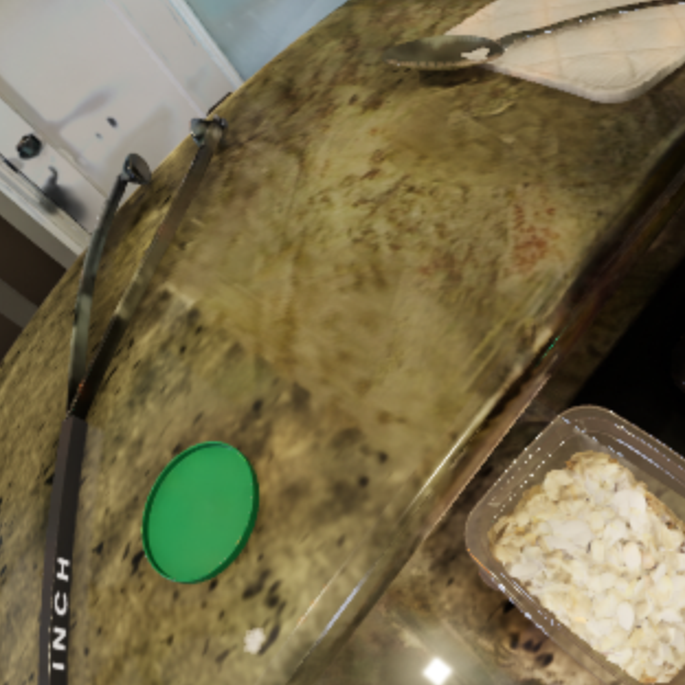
(1) Guess how far the surface at column 240, row 238 is from the lens. Give it in mm.
Solution: 486 mm
(2) Tell me if the surface at column 130, row 440 is farther away than the surface at column 113, row 284.
Solution: No
(3) Report the point-to-point distance between the surface at column 251, row 189 and the surface at column 288, row 66. Give it in mm.
Solution: 207 mm
(4) Let me know the depth of the surface at column 251, row 189. Give it in mm.
Solution: 520 mm
(5) how far behind the surface at column 574, row 207, depth-wise, is the surface at column 288, row 66 in mm?
Solution: 280 mm
